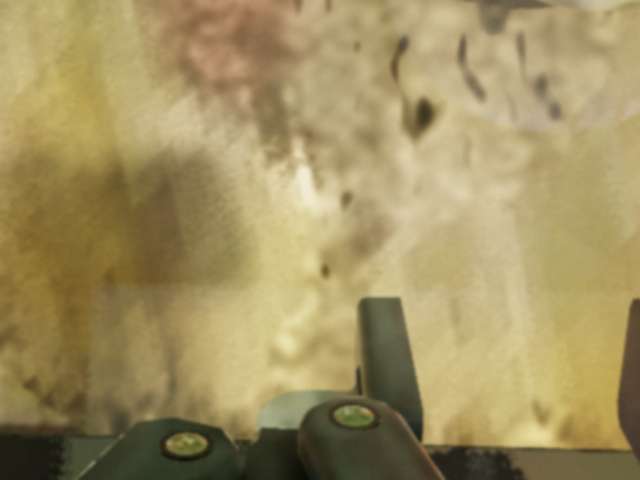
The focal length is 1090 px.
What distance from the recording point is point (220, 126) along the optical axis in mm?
339

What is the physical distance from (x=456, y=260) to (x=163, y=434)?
0.217 metres

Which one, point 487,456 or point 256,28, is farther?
point 256,28

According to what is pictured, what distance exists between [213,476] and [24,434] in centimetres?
22.4

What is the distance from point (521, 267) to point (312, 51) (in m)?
0.093

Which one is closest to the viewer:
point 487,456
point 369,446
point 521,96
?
point 369,446

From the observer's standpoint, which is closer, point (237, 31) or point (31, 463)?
point (31, 463)

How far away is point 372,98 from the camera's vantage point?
33.9 cm

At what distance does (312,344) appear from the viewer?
32.4 cm

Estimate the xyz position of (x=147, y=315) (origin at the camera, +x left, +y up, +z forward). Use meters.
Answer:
(0.052, -0.023, 0.328)

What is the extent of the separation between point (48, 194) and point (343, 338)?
102mm

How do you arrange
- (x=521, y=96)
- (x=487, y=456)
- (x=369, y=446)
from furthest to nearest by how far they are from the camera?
1. (x=521, y=96)
2. (x=487, y=456)
3. (x=369, y=446)

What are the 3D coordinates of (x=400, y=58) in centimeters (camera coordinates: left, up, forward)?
(-2.5, 5.7, 34.2)

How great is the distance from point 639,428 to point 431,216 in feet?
0.569

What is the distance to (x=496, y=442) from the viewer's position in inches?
12.44

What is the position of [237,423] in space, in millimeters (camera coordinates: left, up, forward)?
(24, -54, 320)

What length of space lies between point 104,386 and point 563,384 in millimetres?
134

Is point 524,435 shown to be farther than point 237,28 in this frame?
No

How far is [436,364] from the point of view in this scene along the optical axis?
1.054ft

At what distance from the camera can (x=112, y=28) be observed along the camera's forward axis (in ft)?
1.141

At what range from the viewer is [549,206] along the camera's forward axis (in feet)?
1.082

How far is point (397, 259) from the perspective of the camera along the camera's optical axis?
1.077 feet

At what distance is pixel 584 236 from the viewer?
0.327 meters
